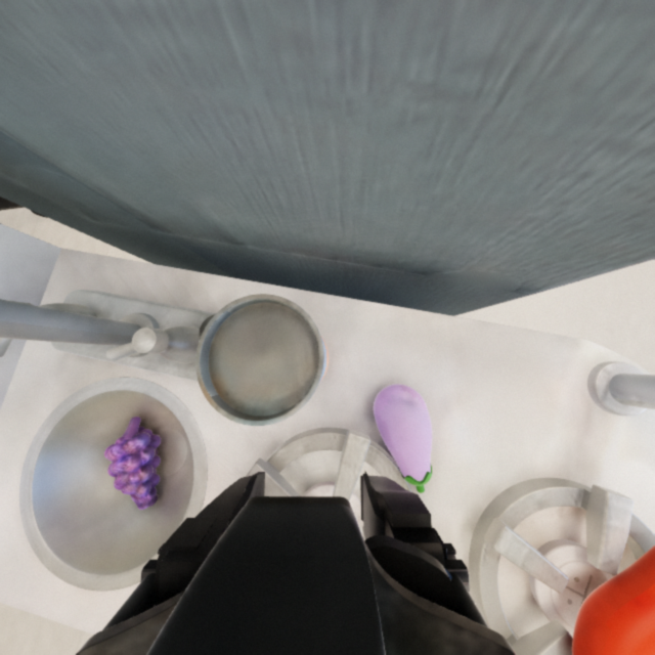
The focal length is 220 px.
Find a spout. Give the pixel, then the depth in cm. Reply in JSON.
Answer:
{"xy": [38, 323], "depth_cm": 11.8}

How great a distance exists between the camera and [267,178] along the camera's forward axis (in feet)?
0.478

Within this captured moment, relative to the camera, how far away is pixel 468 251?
18.6cm

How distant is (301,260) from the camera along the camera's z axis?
28.5cm

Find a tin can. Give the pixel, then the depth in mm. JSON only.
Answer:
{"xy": [289, 356], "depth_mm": 118}

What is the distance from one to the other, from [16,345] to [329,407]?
0.289 m

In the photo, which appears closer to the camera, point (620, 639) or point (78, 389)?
point (620, 639)

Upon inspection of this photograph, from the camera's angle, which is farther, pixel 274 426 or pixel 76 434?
pixel 76 434

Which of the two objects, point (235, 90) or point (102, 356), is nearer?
point (235, 90)

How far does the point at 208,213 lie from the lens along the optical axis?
0.209m

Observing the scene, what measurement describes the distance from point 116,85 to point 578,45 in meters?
0.177

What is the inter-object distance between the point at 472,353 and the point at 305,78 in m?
0.201

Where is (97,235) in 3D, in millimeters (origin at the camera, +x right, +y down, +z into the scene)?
(-363, -145, 354)

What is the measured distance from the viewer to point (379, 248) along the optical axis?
0.694ft

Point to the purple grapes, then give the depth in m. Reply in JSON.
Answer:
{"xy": [136, 476], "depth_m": 0.207}

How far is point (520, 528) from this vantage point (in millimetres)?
164

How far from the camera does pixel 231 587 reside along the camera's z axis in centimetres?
3.3

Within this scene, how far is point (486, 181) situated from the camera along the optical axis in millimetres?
116

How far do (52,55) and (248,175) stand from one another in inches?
3.33

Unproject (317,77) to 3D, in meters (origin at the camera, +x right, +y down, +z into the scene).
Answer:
(-0.004, -0.095, 0.085)
